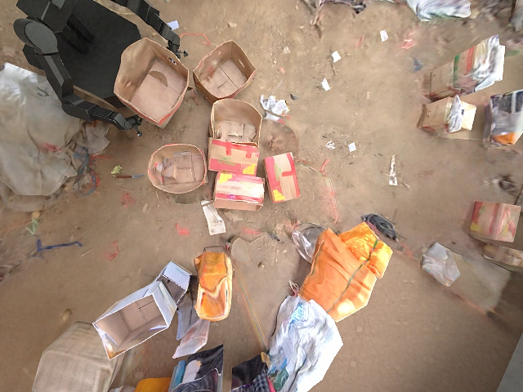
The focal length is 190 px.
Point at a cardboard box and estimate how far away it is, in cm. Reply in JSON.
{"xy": [277, 171], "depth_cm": 169.5}
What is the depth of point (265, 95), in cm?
190.7
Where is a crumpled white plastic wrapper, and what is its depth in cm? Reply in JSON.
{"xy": [283, 109], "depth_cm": 190.9}
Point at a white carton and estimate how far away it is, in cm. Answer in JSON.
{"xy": [122, 316], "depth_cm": 146.8}
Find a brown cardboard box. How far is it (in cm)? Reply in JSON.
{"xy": [138, 68], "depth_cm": 135.5}
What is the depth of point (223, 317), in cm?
132.9
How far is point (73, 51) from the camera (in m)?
1.387
